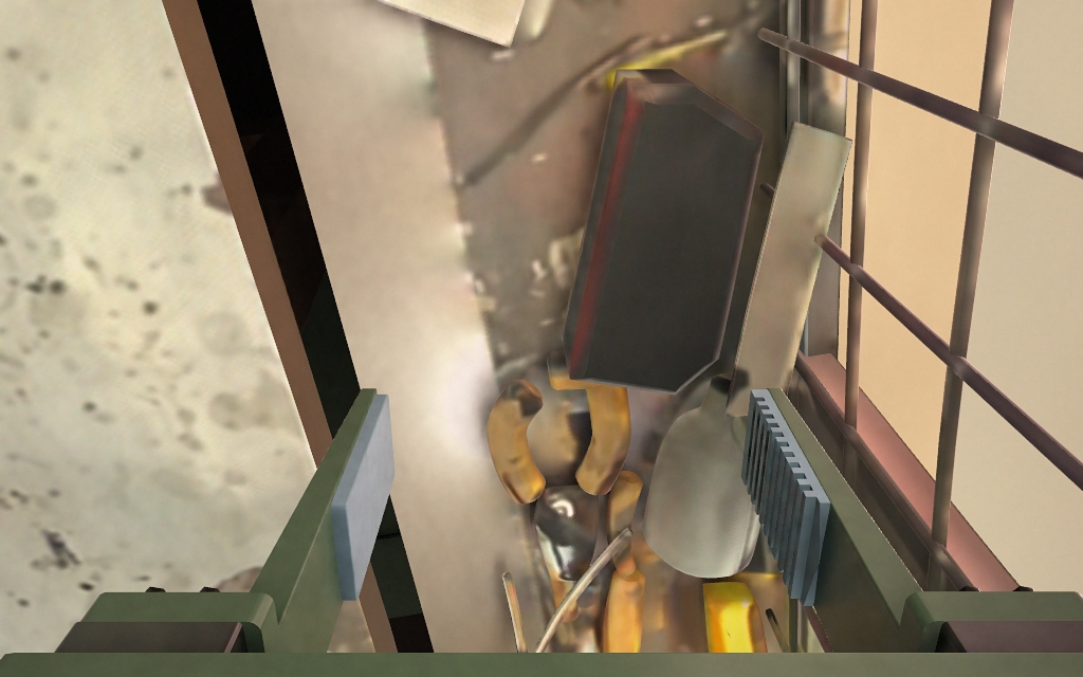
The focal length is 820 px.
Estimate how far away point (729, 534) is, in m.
0.30
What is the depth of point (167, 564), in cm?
25.7
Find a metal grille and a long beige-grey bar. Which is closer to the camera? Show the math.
Metal grille: pixel (984, 146), depth ≈ 15.3 cm
Long beige-grey bar: pixel (826, 164), depth ≈ 23.3 cm
Compare the depths: 15.3 < 23.3
Answer: metal grille
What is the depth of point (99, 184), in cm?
20.1
